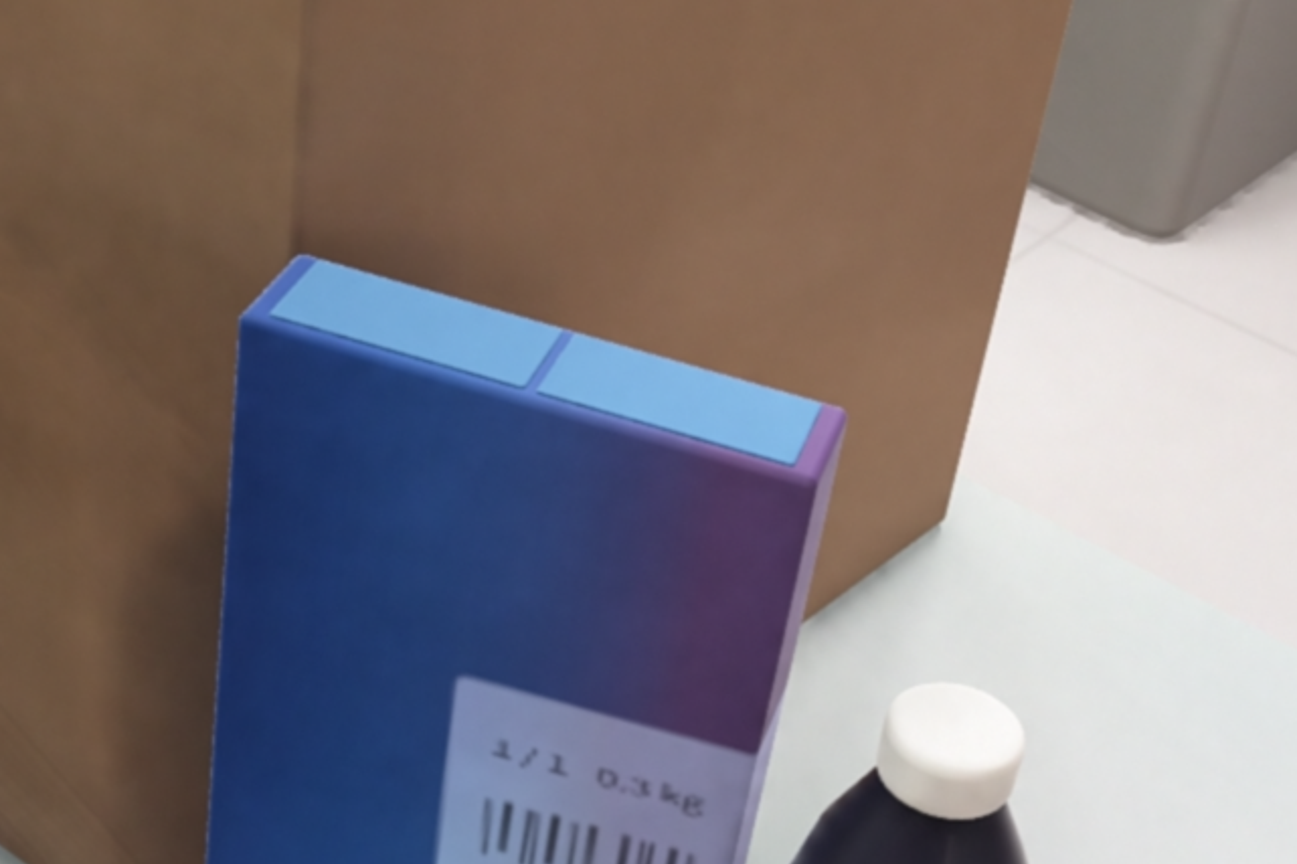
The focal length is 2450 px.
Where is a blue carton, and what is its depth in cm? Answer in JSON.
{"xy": [559, 620], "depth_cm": 57.5}
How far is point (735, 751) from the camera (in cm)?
58.8
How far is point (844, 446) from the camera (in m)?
0.924
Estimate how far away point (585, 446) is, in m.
0.546
